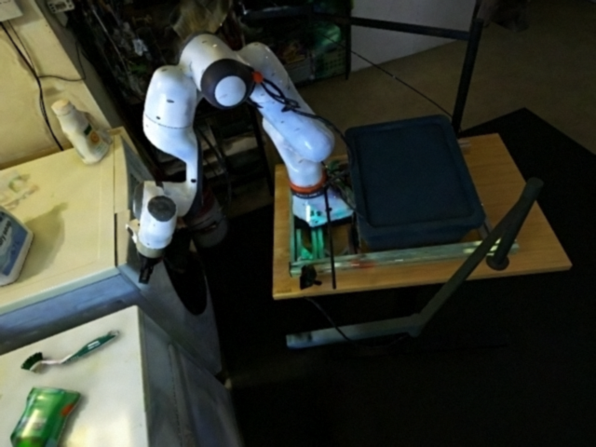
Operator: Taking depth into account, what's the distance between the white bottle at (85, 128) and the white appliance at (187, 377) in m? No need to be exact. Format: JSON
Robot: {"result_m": 0.9}
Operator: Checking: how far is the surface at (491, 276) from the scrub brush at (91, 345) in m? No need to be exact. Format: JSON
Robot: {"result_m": 1.2}
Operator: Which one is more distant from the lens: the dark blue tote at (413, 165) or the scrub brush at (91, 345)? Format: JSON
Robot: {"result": "dark blue tote"}
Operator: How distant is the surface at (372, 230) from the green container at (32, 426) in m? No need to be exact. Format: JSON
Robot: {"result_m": 1.0}
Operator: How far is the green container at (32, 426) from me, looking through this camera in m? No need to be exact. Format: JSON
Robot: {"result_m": 0.9}
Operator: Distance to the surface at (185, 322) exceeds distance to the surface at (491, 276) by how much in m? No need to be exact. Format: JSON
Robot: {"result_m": 0.3}
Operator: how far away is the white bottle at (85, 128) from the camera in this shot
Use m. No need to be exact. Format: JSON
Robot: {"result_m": 1.3}
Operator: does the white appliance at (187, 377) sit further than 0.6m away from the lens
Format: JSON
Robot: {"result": true}
